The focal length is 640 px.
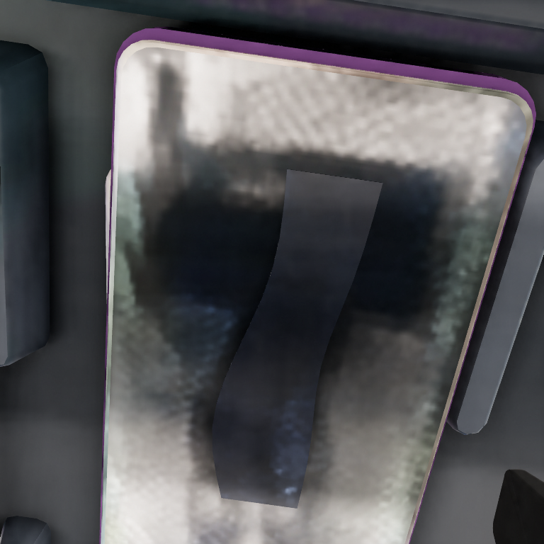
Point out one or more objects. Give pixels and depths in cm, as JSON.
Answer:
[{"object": "phone screen panel", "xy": [331, 193], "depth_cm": 11.9}]

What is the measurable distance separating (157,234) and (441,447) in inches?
3.61

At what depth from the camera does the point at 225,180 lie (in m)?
0.120

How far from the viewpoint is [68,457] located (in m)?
0.169

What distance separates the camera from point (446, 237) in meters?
0.122

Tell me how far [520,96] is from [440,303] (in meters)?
0.042

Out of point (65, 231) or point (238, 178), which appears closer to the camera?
point (238, 178)

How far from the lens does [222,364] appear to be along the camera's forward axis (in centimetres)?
13.6

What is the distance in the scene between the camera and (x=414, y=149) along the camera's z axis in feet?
0.379

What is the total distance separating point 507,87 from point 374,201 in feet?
0.099

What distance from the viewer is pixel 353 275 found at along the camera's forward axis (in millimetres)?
125

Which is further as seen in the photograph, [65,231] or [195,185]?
[65,231]

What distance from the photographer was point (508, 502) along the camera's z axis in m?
0.107

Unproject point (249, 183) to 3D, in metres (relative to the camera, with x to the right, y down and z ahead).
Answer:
(-0.004, -0.017, 0.120)

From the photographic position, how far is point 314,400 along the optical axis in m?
0.137

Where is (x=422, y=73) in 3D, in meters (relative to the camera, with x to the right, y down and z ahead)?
(0.026, -0.035, 0.112)

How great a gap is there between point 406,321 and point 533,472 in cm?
6.7
